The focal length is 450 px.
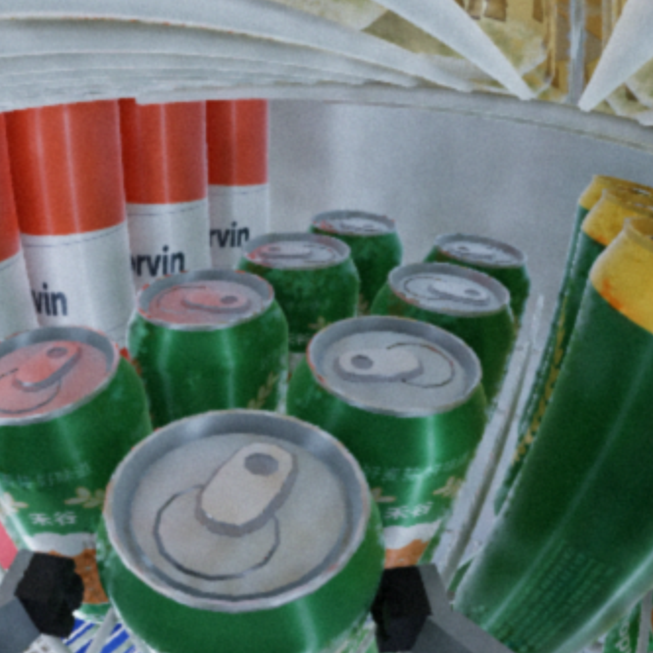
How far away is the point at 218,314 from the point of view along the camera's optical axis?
0.528 ft

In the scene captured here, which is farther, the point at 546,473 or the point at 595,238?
the point at 595,238

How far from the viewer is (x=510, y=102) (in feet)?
0.319

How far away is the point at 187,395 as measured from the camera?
5.94 inches

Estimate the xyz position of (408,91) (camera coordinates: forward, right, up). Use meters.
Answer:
(0.109, 0.024, 0.062)

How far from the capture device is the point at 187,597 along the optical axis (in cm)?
6.3

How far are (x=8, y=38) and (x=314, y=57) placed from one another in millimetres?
51

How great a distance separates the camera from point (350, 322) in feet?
0.510

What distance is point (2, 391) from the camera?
0.108 m

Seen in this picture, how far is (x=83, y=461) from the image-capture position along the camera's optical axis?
10.4cm

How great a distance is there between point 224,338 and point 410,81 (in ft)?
0.326

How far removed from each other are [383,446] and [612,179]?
0.206 metres

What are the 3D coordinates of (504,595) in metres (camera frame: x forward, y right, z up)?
(0.124, 0.061, -0.088)

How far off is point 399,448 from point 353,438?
0.012 metres

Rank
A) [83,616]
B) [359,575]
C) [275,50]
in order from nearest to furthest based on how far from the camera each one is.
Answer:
[275,50], [359,575], [83,616]

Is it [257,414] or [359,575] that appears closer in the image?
[359,575]

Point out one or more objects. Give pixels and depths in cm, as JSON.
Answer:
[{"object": "short green can", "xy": [230, 530], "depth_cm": 8.0}, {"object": "wire shelf", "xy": [197, 61], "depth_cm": 6.3}]

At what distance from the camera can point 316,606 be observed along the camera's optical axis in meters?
0.069
